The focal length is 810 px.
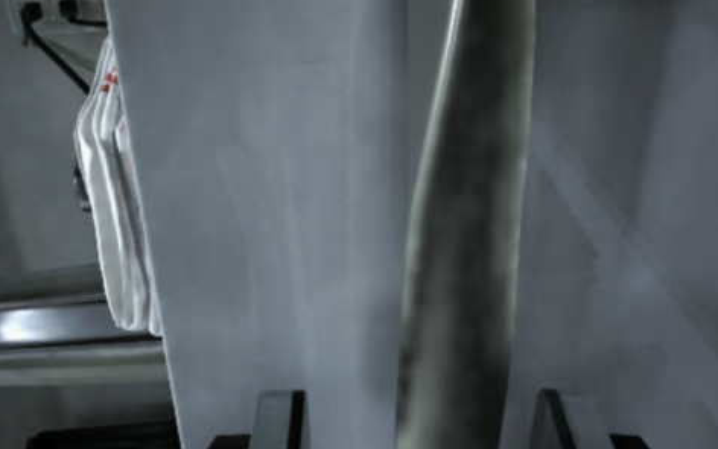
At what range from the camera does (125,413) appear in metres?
1.420

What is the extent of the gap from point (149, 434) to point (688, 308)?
128.4 cm

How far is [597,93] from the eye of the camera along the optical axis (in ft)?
0.365

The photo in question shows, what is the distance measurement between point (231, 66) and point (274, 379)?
5.4cm

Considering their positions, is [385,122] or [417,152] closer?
[417,152]

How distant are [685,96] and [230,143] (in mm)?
63

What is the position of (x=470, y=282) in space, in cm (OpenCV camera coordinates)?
(1.3, 0.6, 9.1)

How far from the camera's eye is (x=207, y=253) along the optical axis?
0.380 feet

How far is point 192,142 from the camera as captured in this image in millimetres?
106

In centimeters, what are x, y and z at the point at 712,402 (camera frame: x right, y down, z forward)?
(6.6, 3.3, 15.0)

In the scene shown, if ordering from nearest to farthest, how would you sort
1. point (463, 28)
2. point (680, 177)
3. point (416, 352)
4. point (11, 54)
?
point (463, 28) < point (416, 352) < point (680, 177) < point (11, 54)

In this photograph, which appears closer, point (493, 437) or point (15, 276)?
point (493, 437)

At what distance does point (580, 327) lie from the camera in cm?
13.5

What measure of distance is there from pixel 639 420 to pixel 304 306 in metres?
0.070

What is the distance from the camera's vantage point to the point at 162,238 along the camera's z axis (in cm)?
11.3

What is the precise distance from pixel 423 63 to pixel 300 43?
23 mm

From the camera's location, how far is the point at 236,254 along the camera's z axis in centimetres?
11.7

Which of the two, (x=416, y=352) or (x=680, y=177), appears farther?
(x=680, y=177)

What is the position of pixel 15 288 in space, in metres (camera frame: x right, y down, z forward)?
(-0.375, 0.070, 0.885)

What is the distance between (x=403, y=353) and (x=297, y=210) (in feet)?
0.091

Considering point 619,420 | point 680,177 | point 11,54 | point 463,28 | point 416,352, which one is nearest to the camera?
point 463,28

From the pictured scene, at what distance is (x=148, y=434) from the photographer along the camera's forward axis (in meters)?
1.313

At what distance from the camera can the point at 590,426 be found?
3.96 inches
